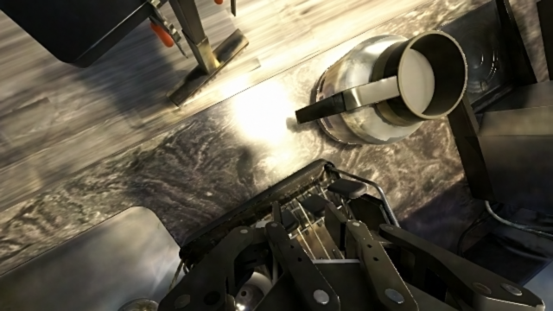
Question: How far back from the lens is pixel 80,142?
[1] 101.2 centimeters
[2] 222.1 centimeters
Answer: 1

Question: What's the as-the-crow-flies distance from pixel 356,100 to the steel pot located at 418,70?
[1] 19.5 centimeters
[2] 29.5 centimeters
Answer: 1

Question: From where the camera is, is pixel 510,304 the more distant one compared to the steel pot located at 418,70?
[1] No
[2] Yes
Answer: 1

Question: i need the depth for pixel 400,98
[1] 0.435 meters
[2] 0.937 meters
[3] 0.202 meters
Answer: 3

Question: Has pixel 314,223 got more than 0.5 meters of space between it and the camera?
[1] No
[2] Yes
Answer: 1

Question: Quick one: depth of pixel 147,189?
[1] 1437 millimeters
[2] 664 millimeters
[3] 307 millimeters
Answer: 3

